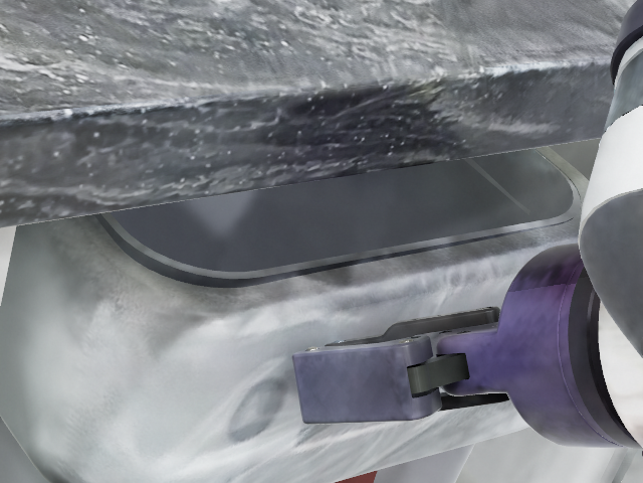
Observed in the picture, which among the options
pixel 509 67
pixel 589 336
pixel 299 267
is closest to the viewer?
pixel 589 336

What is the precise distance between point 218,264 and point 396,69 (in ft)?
1.447

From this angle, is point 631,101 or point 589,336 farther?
point 589,336

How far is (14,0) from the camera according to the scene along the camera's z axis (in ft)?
1.558

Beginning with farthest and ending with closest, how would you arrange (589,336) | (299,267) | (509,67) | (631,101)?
1. (299,267)
2. (509,67)
3. (589,336)
4. (631,101)

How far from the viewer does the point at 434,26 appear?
55.0 cm

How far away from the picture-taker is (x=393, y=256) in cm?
61.2

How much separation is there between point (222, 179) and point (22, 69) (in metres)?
0.075

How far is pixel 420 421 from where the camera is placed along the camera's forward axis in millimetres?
656

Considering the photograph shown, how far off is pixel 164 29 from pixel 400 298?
0.166m

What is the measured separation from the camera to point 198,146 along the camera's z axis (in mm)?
465

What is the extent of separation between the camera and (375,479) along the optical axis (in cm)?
71.1

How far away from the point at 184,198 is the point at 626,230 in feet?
0.530

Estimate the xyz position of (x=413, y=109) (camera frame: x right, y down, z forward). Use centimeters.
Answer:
(3.1, -4.5, 51.8)

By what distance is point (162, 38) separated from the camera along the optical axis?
0.481m

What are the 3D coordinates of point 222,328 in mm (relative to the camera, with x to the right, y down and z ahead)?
(-36, 32, 549)

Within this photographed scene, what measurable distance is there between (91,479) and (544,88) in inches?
8.94

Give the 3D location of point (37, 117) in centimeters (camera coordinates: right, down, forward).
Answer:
(-7.9, -3.4, 42.1)

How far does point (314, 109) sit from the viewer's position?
48.7 cm

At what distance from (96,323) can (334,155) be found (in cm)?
11.4

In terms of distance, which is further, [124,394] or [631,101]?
[124,394]

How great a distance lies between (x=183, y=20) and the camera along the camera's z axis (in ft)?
1.629

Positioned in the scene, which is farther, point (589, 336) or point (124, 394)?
point (124, 394)
